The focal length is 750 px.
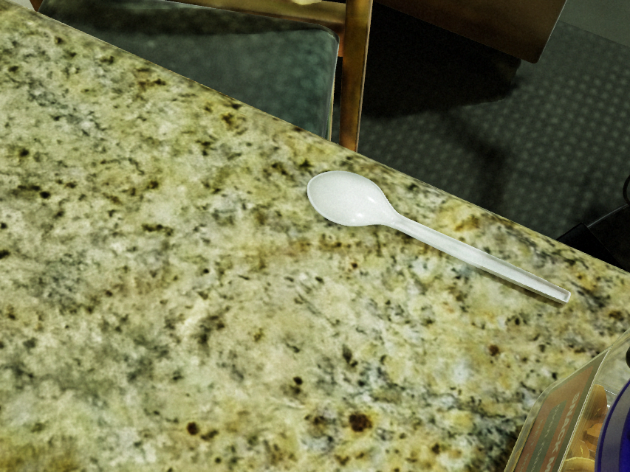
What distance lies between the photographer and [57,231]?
46.0 cm

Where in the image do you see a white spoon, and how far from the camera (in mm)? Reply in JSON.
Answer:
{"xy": [326, 192], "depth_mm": 460}

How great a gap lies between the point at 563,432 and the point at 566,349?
127mm

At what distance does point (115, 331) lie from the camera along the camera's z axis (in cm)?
43.6

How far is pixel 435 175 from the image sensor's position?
5.141 ft

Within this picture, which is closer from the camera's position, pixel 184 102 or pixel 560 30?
pixel 184 102

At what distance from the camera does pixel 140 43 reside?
91.0 cm

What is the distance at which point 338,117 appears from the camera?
1.621 meters

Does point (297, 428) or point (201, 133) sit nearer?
point (297, 428)

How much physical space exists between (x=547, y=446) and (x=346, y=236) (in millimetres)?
180

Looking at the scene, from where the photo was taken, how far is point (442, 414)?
0.418m

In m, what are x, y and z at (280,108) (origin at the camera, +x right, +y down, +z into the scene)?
(-0.041, -0.150, 0.882)

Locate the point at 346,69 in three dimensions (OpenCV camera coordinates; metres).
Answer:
(0.044, -0.235, 1.057)

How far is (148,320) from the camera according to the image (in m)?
0.439

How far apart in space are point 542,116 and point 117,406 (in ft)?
4.572

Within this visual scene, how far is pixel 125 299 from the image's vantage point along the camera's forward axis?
44.4cm

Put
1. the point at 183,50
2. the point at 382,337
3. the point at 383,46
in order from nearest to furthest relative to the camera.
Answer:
the point at 382,337, the point at 183,50, the point at 383,46

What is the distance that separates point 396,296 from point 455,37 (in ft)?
4.519
